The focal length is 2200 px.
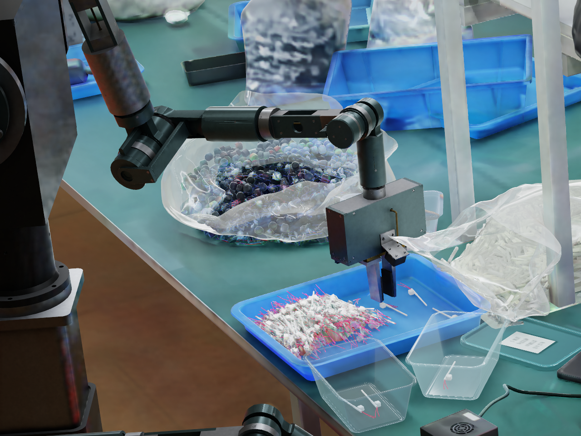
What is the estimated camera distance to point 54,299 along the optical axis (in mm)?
2858

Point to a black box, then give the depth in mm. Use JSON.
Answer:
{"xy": [454, 422], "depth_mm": 2882}

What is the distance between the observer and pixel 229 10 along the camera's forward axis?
4.67 meters

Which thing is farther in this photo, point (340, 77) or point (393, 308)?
point (340, 77)

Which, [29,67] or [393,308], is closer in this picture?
[29,67]

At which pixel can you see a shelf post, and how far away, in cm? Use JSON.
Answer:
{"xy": [462, 183], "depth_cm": 349.0}

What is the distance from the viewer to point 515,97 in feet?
12.99

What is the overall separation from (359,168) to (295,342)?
0.27m

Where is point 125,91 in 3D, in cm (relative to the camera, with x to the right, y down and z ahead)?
(-24.2, -18.6, 322.8)

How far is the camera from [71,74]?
4.42 metres

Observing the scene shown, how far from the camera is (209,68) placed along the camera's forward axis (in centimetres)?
434.1

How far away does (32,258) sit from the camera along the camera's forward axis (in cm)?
284.1

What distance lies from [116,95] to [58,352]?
50.9 cm

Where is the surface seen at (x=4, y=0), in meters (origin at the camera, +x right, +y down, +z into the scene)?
(-0.346, -0.263, 2.666)

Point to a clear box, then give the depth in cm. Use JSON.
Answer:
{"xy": [334, 374], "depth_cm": 309.7}

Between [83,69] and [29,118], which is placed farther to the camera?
[83,69]

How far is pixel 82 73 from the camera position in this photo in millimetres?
4417

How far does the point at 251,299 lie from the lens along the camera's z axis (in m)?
3.33

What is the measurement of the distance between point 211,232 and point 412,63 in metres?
0.73

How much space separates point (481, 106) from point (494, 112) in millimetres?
27
